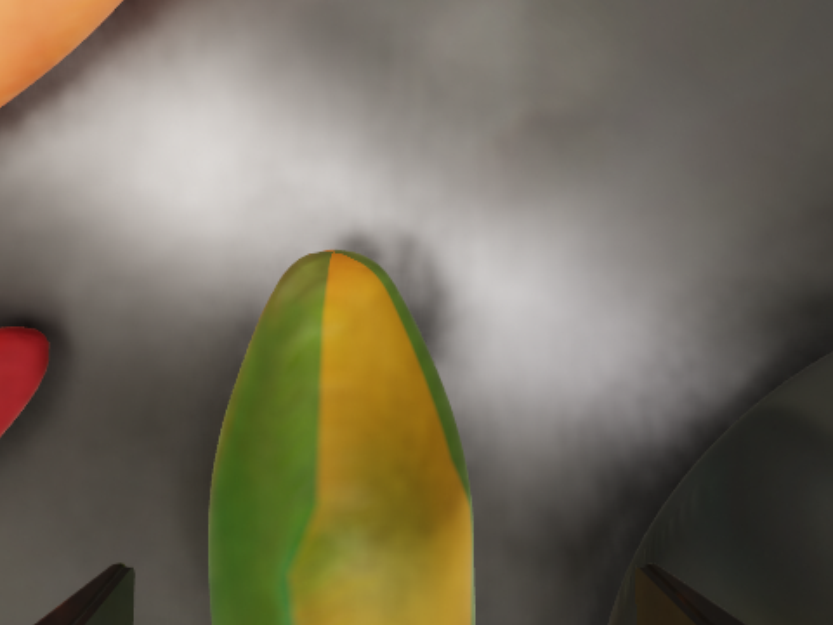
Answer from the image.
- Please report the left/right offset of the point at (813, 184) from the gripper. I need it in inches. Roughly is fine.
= 3 to the right
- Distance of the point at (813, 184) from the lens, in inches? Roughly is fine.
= 5
